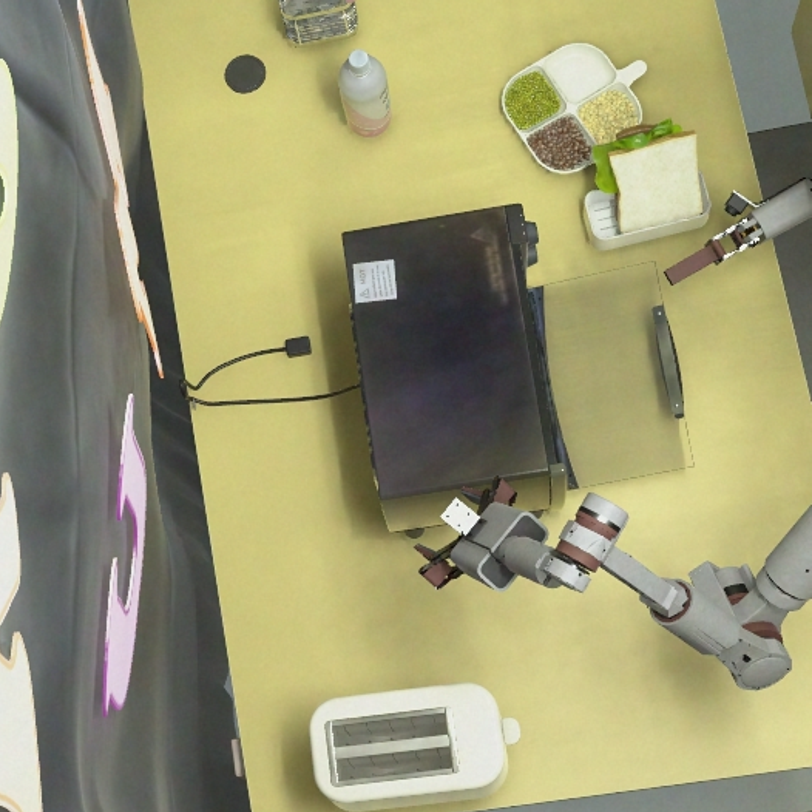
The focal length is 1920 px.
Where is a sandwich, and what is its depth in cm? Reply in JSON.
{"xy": [641, 159], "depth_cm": 249.6}
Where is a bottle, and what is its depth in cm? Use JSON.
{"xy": [366, 107], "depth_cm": 256.6}
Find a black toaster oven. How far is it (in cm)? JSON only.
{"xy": [454, 298], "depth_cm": 238.6}
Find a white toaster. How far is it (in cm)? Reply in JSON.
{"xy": [443, 727], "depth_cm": 239.8}
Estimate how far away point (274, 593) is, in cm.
254.3
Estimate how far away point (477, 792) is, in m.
2.341
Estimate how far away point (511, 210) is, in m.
2.403
